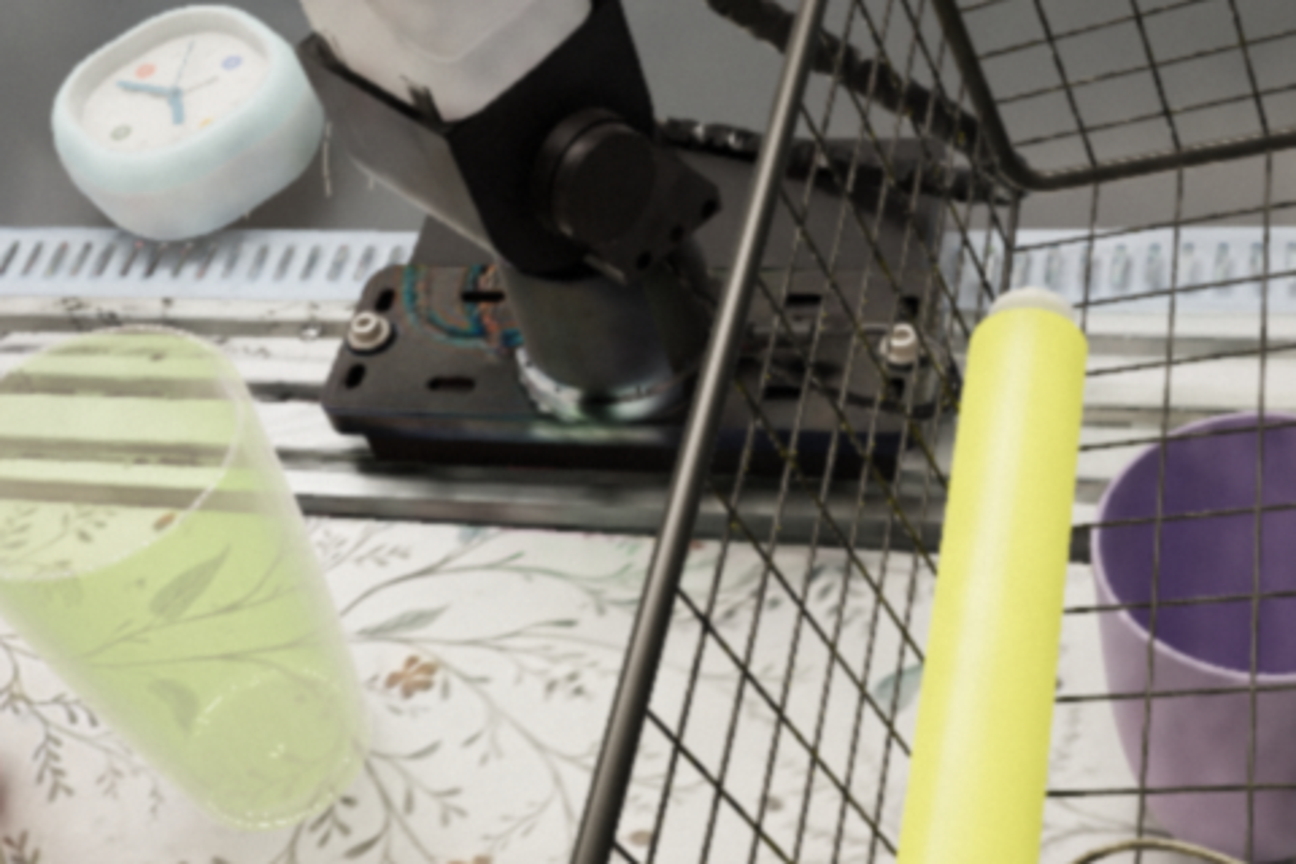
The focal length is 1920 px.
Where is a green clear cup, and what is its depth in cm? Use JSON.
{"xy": [87, 500], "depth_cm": 53.2}
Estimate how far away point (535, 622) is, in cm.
59.7
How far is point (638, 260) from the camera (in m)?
0.55
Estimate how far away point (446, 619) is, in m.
0.60
